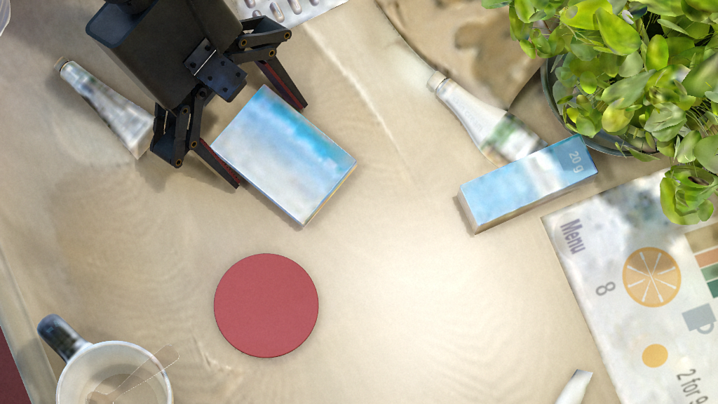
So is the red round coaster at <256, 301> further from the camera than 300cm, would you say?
Nope.
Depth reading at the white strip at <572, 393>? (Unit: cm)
Around 183cm.
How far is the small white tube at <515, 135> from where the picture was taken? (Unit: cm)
Around 186cm.
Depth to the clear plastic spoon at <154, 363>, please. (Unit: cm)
Around 168cm.
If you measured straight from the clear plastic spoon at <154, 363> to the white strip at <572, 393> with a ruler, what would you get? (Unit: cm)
Around 37cm.
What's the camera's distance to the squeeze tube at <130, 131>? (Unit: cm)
Around 184cm.
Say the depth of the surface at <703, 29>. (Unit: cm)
Around 175cm.
